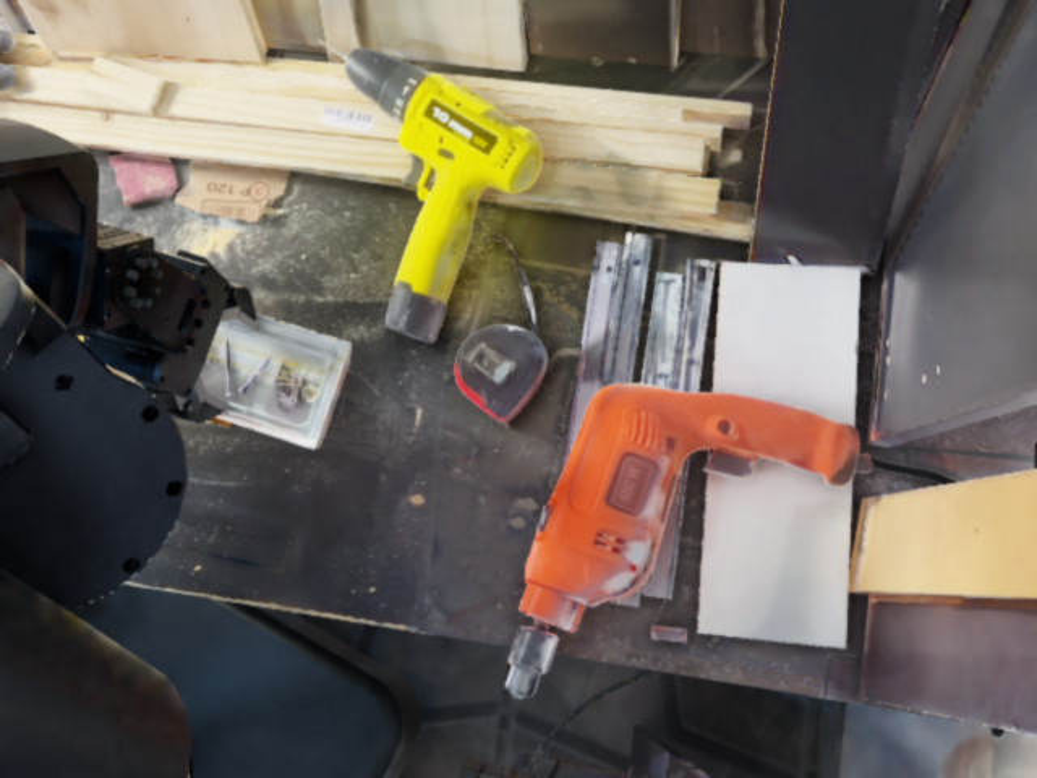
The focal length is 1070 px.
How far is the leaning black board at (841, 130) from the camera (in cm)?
69.6
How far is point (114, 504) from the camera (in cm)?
33.9
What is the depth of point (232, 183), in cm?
89.0
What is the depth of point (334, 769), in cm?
136.2
